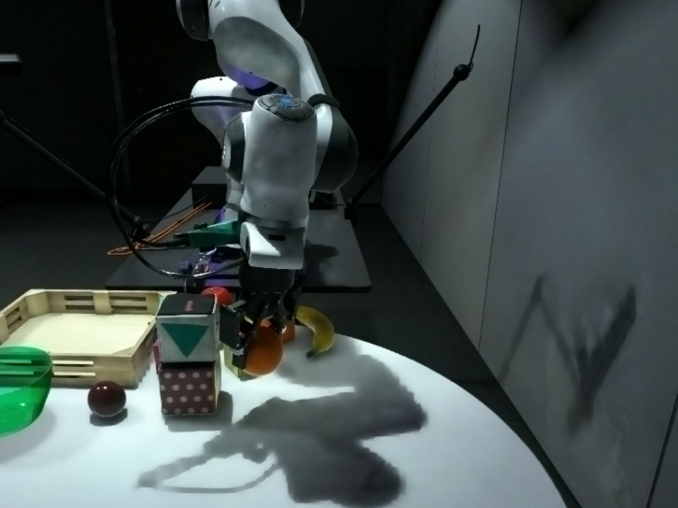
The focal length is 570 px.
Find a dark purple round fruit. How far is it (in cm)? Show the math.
Location: (114, 401)
Endpoints: (88, 398), (125, 398)
Apparent size = 125 - 88 = 37 px
True size ≈ 5.1 cm
Distance from the camera = focal length · true size / apparent size = 570 · 5.1 / 37 = 78.6 cm
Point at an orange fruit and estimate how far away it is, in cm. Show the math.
Location: (268, 355)
Endpoints: (259, 375), (271, 328)
Apparent size = √((271 - 259)² + (375 - 328)²) = 49 px
True size ≈ 6.6 cm
Distance from the camera = focal length · true size / apparent size = 570 · 6.6 / 49 = 76.8 cm
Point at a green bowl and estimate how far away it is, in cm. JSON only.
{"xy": [16, 399], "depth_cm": 74.4}
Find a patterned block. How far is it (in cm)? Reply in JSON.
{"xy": [200, 387], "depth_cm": 81.6}
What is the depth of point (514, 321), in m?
2.18
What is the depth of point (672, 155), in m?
1.27
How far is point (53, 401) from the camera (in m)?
0.87
